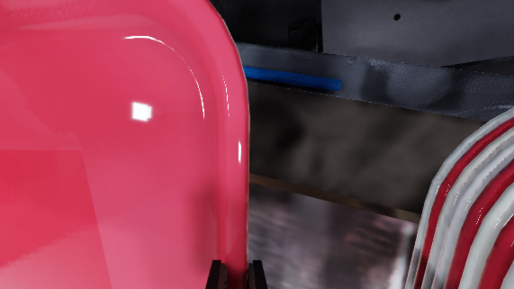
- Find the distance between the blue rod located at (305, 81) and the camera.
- ~31.5 cm.
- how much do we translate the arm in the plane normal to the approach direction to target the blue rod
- Right 8.6 cm, then up 10.8 cm.
